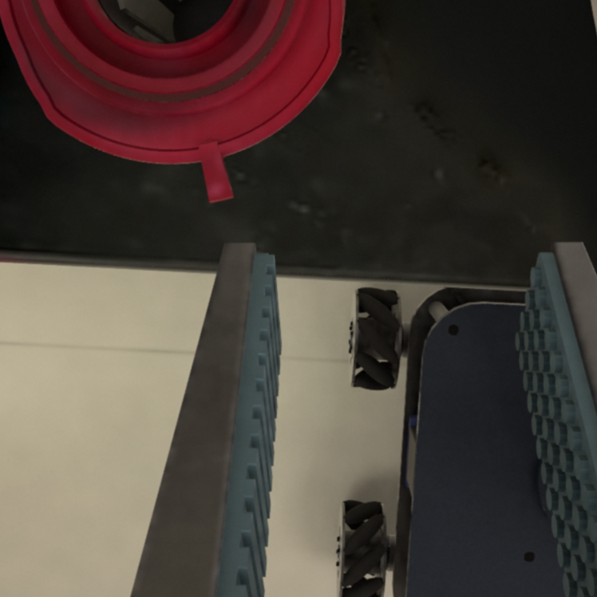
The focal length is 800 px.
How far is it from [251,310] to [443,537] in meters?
0.914

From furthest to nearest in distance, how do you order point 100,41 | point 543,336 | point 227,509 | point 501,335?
point 501,335, point 100,41, point 543,336, point 227,509

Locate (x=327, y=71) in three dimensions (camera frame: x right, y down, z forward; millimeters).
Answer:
(7, -56, 194)

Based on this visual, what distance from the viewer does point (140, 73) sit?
195 millimetres

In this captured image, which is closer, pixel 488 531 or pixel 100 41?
pixel 100 41

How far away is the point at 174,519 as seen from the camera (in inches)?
3.69

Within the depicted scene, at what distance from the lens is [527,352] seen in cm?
13.0

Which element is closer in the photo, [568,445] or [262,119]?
[568,445]

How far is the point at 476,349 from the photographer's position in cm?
92.7

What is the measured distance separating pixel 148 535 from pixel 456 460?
0.897 m

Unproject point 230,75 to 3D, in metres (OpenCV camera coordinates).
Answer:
(-0.016, -0.053, 0.190)

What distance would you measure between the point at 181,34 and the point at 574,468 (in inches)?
9.10

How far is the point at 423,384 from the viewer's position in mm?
935

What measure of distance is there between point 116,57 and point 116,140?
0.020 m

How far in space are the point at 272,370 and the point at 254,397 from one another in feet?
0.053

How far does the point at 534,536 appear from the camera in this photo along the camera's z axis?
0.964 meters

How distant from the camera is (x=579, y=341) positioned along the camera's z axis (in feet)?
0.357

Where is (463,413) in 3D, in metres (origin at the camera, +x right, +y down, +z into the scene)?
(0.194, 0.134, 0.940)

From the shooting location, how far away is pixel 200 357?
0.359 ft

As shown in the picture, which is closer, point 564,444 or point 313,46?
point 564,444

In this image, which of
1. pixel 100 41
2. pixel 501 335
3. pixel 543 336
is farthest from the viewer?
pixel 501 335

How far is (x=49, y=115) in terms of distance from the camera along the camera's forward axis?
19.7 centimetres

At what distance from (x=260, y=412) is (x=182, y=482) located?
1.4 cm
